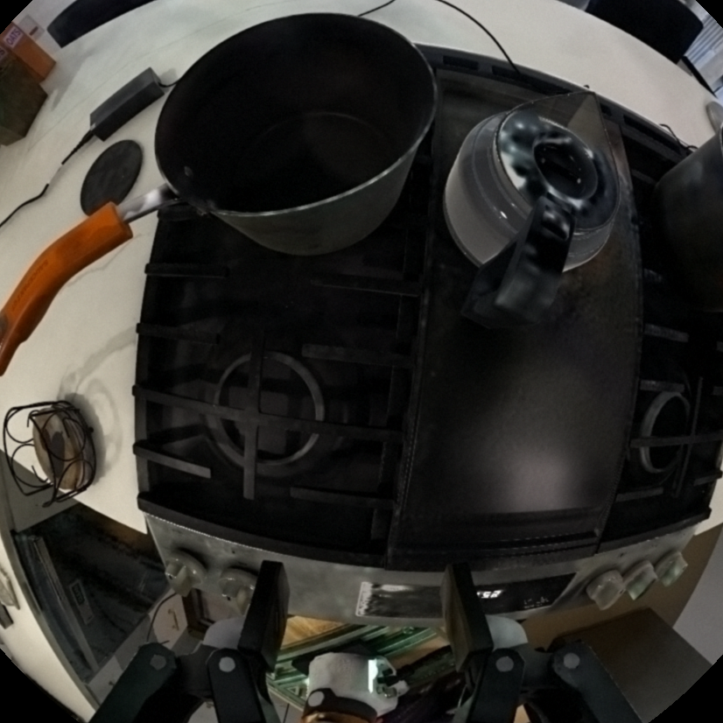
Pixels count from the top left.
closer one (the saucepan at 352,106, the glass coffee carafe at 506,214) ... The glass coffee carafe.
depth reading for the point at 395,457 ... 271 mm.
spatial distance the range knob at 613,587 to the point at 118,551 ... 1298 mm.
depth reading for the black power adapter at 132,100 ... 252 mm.
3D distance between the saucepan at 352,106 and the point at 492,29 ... 308 mm.
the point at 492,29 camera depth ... 258 mm.
